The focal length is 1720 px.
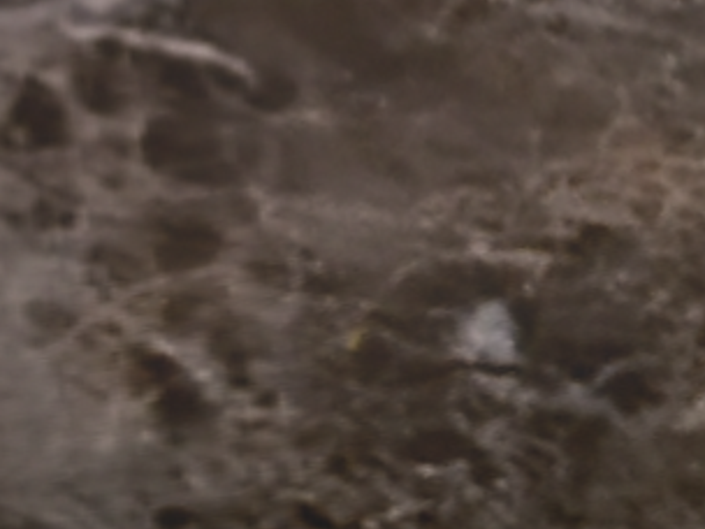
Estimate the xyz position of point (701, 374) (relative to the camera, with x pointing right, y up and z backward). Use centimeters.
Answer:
(4.4, -1.4, -21.9)

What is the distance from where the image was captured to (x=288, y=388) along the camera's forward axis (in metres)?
0.215

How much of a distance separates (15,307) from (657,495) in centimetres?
8.4

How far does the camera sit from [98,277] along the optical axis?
217mm

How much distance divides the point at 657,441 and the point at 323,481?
0.042 meters

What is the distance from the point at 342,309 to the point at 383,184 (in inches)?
0.69

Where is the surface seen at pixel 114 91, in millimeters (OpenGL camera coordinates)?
(-31, 23, -223)

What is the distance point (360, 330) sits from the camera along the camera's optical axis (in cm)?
21.8

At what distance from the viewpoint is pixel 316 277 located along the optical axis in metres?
0.219

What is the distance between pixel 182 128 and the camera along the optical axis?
0.223 meters

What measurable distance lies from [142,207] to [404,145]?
35mm

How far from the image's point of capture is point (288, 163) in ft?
0.730

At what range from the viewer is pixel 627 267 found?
0.222 m

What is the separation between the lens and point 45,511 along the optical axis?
0.686 ft

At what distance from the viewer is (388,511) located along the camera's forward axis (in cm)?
21.2

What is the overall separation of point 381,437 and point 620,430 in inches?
1.18

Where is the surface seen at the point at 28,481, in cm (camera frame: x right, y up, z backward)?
(-4.0, -2.7, -21.0)
